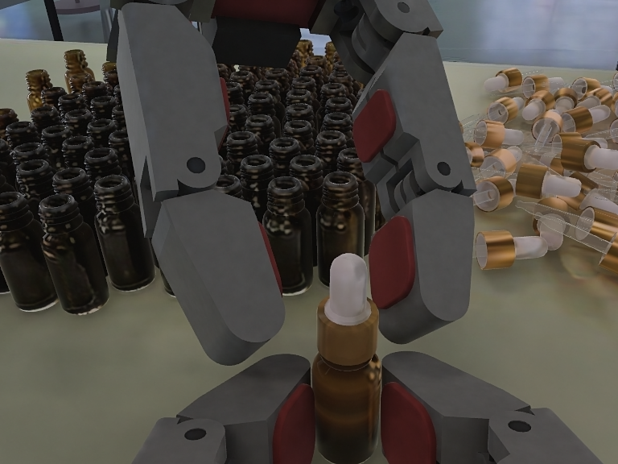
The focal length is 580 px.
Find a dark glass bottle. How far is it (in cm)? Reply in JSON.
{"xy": [335, 242], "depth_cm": 28.0}
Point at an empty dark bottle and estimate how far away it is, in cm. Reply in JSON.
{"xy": [76, 254], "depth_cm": 26.8}
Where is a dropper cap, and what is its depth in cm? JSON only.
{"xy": [360, 333], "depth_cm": 17.8}
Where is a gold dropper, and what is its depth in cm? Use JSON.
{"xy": [598, 244], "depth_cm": 29.8}
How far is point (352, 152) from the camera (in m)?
0.30
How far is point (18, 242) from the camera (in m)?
0.27
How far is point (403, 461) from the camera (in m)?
0.19
